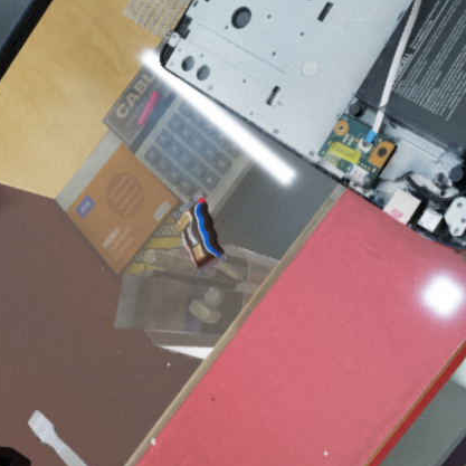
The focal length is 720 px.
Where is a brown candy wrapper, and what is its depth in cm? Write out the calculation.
Location: (206, 249)
Opposite edges: (182, 240), (213, 226)
Apparent span = sqrt((213 - 182)**2 + (240 - 226)**2) = 34 px
Physical span ~ 2.0 cm
Distance = focal length * physical span / apparent span = 720 * 2.0 / 34 = 42.4 cm
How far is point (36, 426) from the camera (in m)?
0.443
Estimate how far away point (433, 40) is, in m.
0.365
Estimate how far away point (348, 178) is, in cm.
37.3
